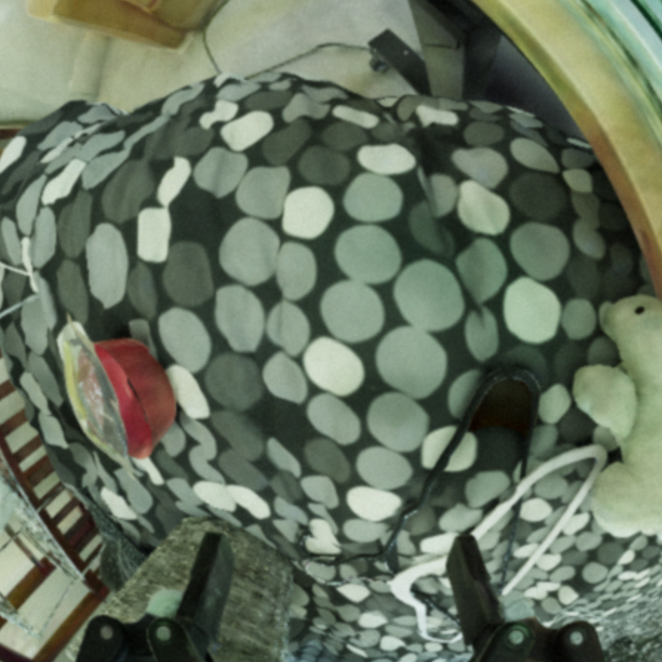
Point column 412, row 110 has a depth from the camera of 276 millimeters.
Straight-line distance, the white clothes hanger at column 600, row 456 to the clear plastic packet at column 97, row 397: 380 millimeters.
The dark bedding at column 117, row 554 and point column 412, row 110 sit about 920 millimeters from each other.
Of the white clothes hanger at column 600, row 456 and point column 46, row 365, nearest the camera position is the white clothes hanger at column 600, row 456.
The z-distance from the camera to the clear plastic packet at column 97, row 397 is 211 millimeters.
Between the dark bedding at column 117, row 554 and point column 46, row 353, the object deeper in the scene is the dark bedding at column 117, row 554.
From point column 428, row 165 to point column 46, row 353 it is 536 millimeters.
